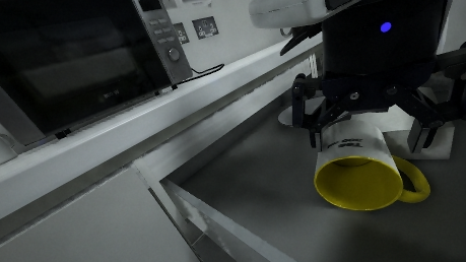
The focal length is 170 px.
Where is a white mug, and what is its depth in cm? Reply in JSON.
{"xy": [354, 161], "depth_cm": 26.8}
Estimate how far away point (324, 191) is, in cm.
23.3
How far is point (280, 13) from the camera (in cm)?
9.8
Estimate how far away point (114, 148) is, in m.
0.220
